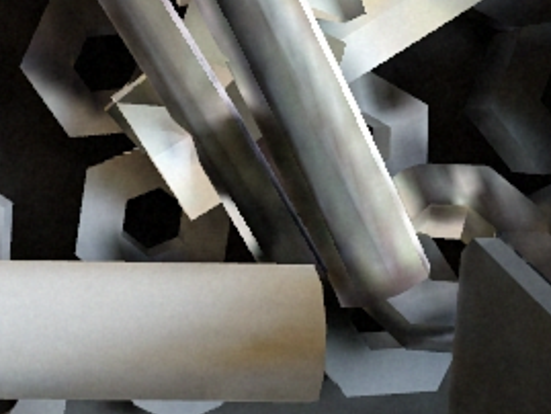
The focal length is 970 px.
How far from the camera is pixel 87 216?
0.338 feet

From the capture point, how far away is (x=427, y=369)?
0.109 m

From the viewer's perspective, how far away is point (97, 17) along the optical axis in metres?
0.102

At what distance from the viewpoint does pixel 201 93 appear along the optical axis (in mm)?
93

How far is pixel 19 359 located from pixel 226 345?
0.056ft

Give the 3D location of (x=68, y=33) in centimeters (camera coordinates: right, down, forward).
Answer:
(-2.2, -1.8, 10.1)

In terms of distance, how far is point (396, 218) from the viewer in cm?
9.8

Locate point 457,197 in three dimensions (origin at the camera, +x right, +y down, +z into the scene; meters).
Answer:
(0.019, -0.001, 0.107)

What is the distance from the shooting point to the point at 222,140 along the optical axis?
94 millimetres

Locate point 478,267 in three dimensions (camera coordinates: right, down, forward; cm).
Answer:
(1.5, 0.5, 7.6)

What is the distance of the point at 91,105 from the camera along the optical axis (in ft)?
0.335

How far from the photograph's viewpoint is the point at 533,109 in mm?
110

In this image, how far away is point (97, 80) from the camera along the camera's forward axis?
0.110 m
